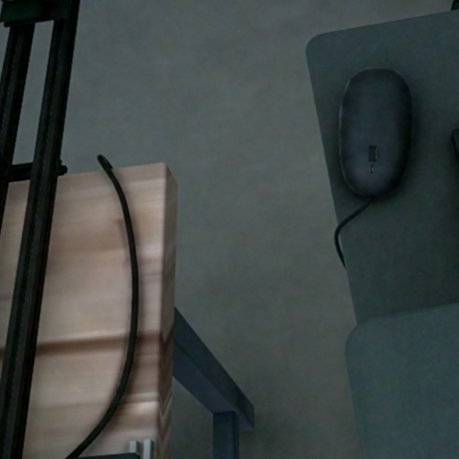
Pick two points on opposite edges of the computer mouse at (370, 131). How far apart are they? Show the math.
Real size ~ 6.0 cm
Opposite edges: (339, 131), (412, 131)
Size in pixels = 412 - 339 = 73 px
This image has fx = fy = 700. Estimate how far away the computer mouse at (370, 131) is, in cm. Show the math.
Distance from the camera = focal length * real size / size in pixels = 700 * 6.0 / 73 = 57.5 cm
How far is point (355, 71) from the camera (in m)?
0.637
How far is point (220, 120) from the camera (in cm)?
177.4
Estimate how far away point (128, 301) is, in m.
0.647
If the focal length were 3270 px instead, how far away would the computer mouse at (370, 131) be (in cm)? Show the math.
Distance from the camera = focal length * real size / size in pixels = 3270 * 6.0 / 73 = 268.8 cm
